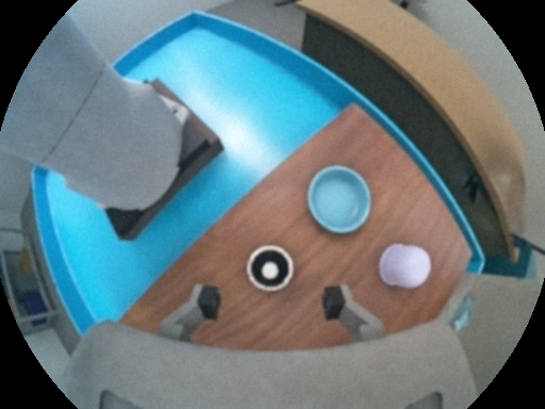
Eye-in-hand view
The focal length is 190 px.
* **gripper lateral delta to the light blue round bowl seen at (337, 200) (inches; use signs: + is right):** 3.0
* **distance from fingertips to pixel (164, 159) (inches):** 6.8
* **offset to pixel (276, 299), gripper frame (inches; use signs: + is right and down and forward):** (0.2, 3.0, 2.1)
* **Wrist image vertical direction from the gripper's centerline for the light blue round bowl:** up
